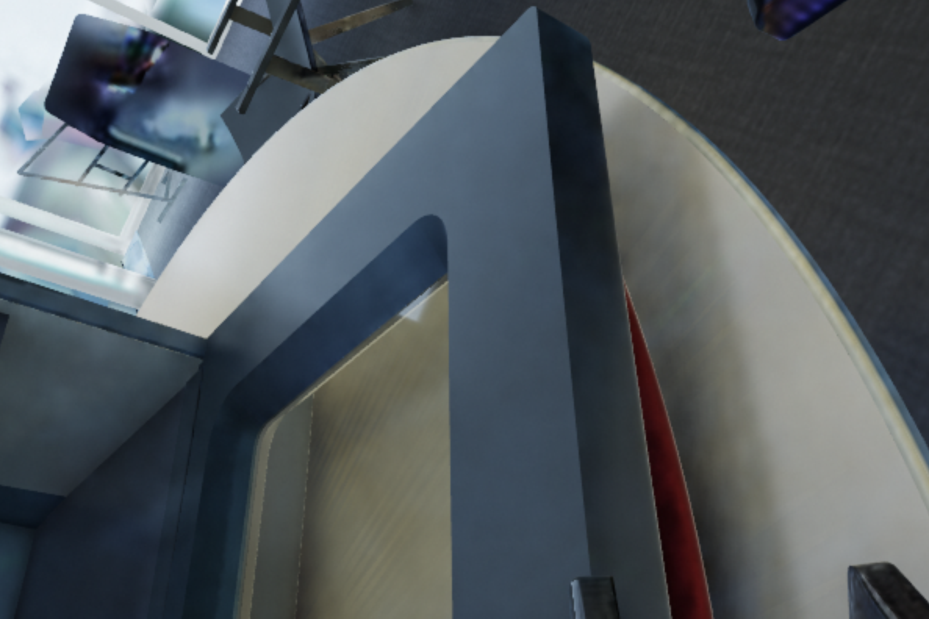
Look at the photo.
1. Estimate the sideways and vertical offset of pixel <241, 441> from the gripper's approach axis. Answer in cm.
14.8 centimeters to the left, 4.0 centimeters down
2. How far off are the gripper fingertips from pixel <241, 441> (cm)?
28.5 centimeters
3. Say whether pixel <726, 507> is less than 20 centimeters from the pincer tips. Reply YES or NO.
YES
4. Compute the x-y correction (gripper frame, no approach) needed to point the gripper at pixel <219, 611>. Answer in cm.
14.4 centimeters to the left, 9.1 centimeters down
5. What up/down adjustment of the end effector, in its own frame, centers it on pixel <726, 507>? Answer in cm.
1.2 centimeters down
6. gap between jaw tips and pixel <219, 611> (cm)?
25.9 centimeters
